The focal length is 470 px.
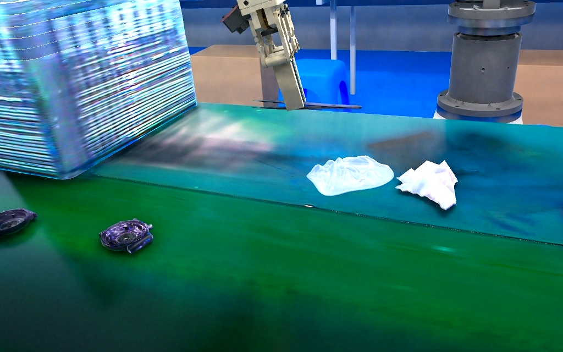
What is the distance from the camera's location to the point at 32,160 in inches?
23.11

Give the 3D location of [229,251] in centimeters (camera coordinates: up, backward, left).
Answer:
(-6.9, -42.5, 4.7)

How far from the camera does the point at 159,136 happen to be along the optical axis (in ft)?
2.27

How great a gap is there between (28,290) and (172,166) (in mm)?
238

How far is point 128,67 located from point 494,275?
52.4 centimetres

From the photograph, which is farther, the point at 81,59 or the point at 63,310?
the point at 81,59

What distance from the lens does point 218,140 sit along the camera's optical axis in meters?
0.66

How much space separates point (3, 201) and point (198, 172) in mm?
227

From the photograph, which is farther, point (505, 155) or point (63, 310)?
point (505, 155)

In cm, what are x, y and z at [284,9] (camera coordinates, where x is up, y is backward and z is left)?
(18.4, -51.6, -0.3)

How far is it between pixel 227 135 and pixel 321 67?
153.9 centimetres

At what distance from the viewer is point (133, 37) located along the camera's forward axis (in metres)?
0.65

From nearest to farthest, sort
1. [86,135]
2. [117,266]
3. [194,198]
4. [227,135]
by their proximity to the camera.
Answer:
1. [117,266]
2. [194,198]
3. [86,135]
4. [227,135]

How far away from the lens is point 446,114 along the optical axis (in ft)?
2.55

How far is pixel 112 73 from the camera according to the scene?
2.037 ft

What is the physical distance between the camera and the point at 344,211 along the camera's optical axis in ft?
1.55

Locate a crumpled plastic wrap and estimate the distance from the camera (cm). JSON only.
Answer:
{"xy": [352, 175], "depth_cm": 49.8}

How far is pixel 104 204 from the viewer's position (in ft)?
1.71
